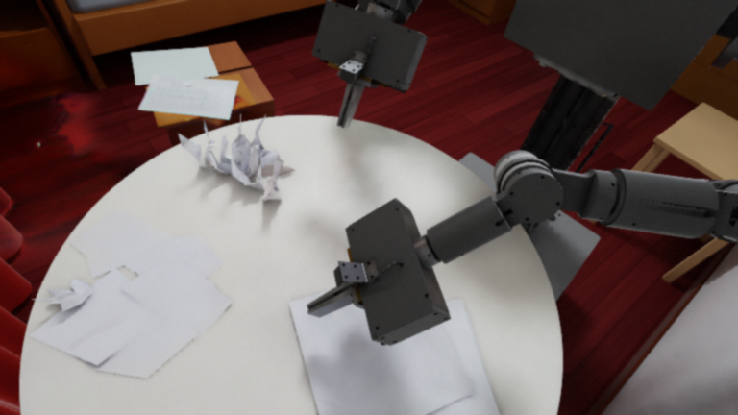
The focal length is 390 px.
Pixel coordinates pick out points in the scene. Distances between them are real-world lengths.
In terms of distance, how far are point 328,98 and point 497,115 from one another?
0.96m

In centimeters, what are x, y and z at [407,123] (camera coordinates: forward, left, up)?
(211.6, -20.9, 45.1)

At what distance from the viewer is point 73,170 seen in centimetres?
167.5

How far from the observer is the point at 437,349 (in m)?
0.58

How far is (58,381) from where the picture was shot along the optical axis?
50.3 cm

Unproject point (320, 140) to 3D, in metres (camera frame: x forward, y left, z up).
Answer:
(0.836, 0.103, 0.141)

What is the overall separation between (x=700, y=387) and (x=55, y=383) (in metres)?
1.18

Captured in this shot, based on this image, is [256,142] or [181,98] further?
[181,98]

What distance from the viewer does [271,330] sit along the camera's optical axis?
1.880 feet

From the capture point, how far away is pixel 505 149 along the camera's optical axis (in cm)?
207.0

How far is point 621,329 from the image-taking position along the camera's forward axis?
148.7 centimetres

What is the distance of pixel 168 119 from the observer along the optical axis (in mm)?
1254

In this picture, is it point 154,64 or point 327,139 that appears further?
point 154,64

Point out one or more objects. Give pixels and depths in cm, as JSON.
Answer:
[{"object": "white sheet", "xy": [181, 66], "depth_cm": 143.1}]

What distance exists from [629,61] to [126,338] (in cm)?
85.7

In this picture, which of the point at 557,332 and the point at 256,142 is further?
the point at 256,142

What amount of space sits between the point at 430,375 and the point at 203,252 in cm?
40.0

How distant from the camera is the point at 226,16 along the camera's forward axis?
208.9cm
